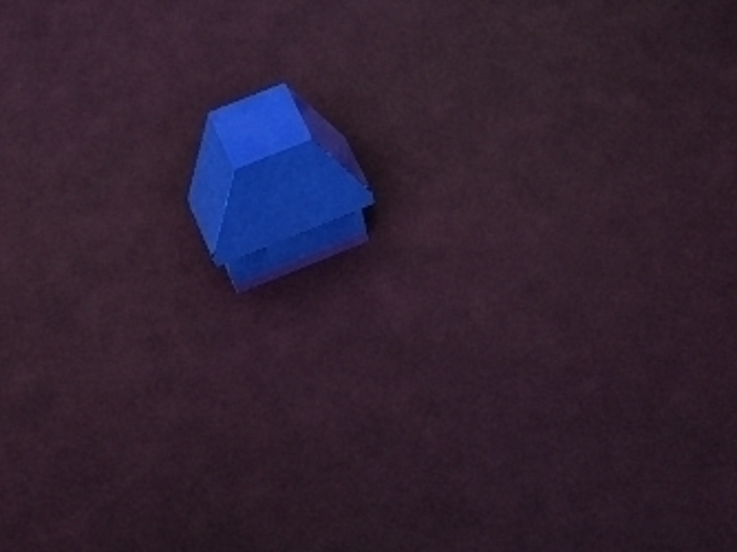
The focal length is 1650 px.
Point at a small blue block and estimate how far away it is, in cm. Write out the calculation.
Location: (265, 204)
Edge pixels: (194, 215), (350, 152)
Span in the image = √((350 − 194)² + (215 − 152)²) = 168 px
Physical span ≈ 2.1 cm
Depth = focal length × physical span / span in the image = 1650 × 2.1 / 168 = 20.6 cm
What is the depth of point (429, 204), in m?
0.217
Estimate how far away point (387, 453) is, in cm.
20.2
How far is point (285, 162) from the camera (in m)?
0.193
